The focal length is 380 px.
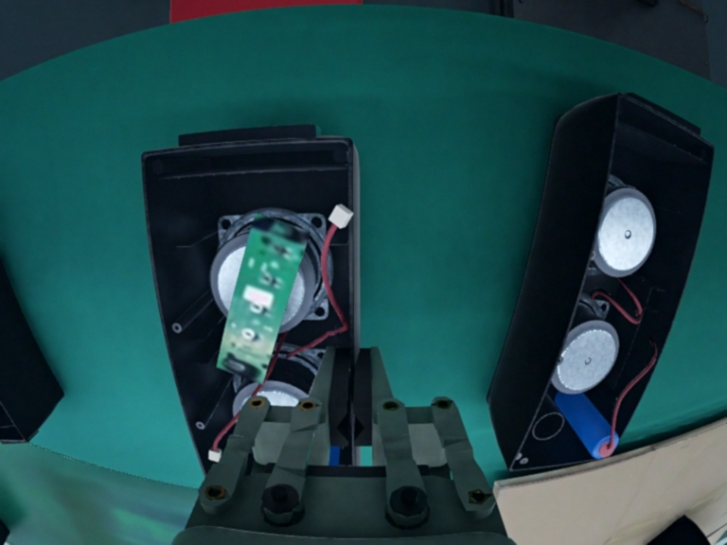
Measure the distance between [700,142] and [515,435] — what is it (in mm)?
208

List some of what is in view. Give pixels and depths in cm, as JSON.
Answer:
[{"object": "green circuit board", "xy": [271, 271], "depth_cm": 16.7}, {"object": "black speaker housing", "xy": [619, 206], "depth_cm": 17.6}]

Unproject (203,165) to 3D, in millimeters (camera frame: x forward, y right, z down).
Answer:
(183, -85, -57)

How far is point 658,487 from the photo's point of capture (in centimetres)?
29.2

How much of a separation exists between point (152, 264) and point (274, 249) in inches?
2.20

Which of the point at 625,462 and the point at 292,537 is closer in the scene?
the point at 292,537

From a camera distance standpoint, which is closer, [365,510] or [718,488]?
[365,510]

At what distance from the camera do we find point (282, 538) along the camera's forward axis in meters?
0.073

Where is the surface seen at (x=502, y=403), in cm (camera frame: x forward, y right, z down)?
(22.3, 9.0, 8.5)

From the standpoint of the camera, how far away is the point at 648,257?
0.205 metres

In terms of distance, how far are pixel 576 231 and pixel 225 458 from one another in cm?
18.3

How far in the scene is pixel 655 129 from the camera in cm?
16.3

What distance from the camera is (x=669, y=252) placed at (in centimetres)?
18.6

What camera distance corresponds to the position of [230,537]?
71 millimetres

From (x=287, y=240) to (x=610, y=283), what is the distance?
0.715 feet

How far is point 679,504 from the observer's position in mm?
310

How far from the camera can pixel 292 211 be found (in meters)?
0.204

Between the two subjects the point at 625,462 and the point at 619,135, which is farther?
the point at 625,462
